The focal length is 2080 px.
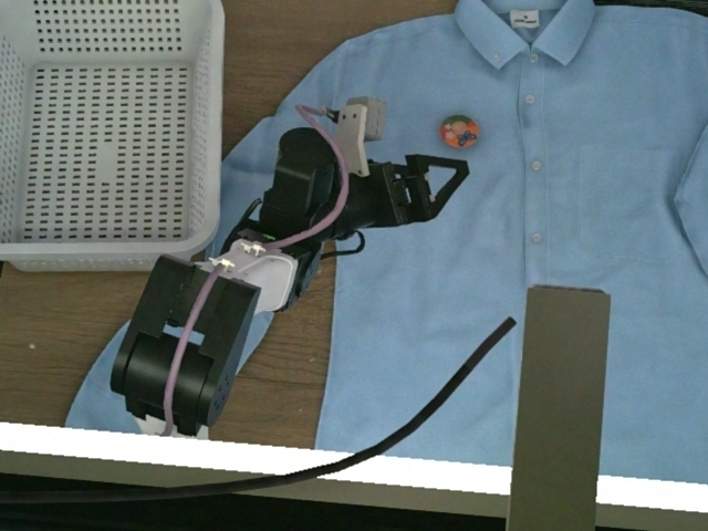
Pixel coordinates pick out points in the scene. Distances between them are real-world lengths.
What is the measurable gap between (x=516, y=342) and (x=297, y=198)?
360 millimetres

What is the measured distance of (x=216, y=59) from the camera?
227.0 centimetres

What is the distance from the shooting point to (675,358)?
7.249ft

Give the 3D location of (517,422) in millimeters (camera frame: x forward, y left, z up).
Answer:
(1110, -87, -83)

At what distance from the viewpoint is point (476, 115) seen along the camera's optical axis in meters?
2.360

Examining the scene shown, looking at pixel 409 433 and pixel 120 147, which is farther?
pixel 120 147

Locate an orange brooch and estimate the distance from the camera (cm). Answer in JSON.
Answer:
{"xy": [454, 128], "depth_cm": 233.7}

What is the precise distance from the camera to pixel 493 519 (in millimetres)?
1124

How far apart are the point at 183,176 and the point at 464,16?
0.379 meters

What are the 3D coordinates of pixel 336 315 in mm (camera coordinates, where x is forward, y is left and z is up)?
(2231, 18, -54)

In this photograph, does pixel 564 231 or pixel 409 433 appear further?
pixel 564 231

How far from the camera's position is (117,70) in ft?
7.833

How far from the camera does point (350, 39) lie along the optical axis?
2.405 meters

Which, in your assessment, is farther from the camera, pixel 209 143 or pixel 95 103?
pixel 95 103

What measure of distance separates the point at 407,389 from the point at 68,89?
1.767ft

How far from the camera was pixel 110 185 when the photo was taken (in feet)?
7.587

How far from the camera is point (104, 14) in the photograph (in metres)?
2.343

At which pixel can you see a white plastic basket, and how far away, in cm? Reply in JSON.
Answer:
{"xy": [200, 206], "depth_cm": 222.1}

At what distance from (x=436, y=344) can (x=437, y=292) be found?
0.212 ft
